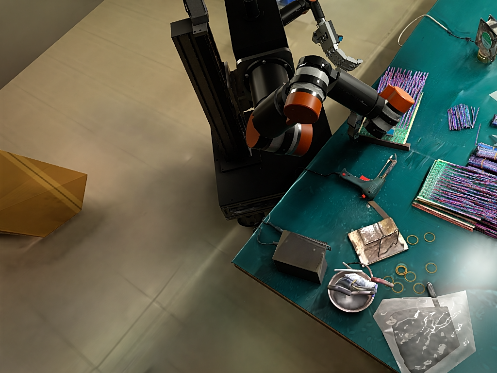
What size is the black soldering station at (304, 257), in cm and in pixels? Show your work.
True size ≈ 16.8 cm
Opposite edges: (276, 249), (327, 264)
Size in the image = √((327 - 276)² + (264 - 249)²) = 53 px
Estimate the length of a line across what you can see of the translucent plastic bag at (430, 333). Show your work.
True size ≈ 23.3 cm
Opposite edges: (385, 339), (472, 329)
Size in the image = √((472 - 385)² + (339 - 329)²) = 88 px
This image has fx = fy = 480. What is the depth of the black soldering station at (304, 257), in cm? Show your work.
Depth = focal length · true size / size in the image = 480 · 16.8 / 53 = 152.2 cm
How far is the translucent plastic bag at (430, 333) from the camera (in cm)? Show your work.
Depth = focal length · true size / size in the image = 480 · 23.3 / 88 = 127.1 cm
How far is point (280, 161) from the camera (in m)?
2.199
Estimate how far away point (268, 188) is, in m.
2.130
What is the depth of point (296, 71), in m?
1.202
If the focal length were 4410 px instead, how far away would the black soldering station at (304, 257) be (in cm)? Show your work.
Depth = focal length · true size / size in the image = 4410 · 16.8 / 53 = 1397.9 cm
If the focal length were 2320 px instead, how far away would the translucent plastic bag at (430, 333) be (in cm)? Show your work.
Depth = focal length · true size / size in the image = 2320 · 23.3 / 88 = 614.3 cm
